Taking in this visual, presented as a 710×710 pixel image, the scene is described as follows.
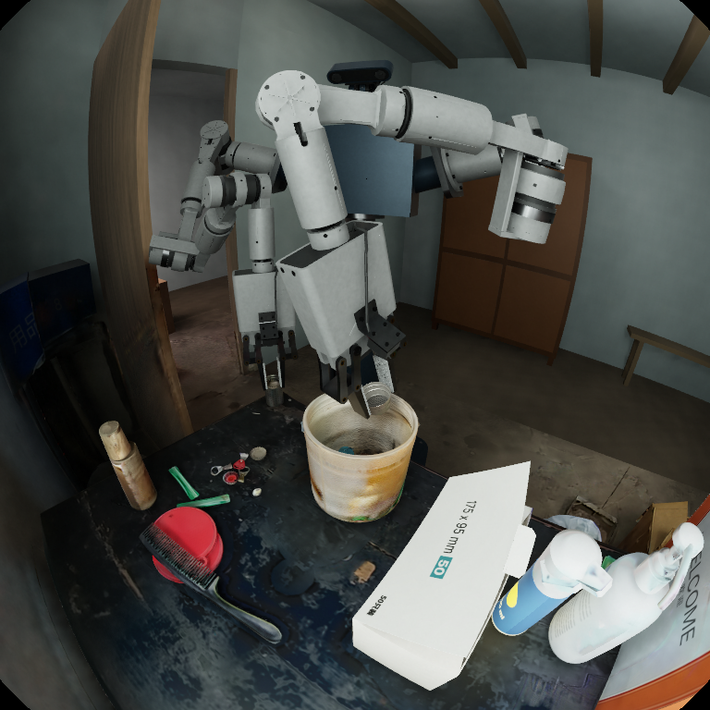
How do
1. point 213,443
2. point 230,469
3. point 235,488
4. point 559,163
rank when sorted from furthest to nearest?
1. point 213,443
2. point 230,469
3. point 235,488
4. point 559,163

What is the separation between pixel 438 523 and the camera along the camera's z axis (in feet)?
0.932

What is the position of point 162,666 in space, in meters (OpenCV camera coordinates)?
(-0.204, 0.329, 0.195)

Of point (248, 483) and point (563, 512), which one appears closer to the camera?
point (248, 483)

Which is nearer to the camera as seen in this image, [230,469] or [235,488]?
[235,488]

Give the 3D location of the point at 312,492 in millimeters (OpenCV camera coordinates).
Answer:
(-63, 201, 454)

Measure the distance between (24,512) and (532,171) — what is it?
1.005m

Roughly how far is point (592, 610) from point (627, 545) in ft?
3.690

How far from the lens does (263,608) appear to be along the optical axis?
0.287 metres

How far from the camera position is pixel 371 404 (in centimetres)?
41.7

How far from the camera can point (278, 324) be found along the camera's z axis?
518 millimetres

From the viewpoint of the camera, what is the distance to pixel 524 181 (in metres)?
0.298

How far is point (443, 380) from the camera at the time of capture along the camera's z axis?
225.6 cm

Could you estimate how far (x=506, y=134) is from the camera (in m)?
0.260

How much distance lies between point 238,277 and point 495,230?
35.9 cm

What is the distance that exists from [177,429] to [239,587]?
90.9cm

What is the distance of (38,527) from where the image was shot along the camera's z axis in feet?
1.311
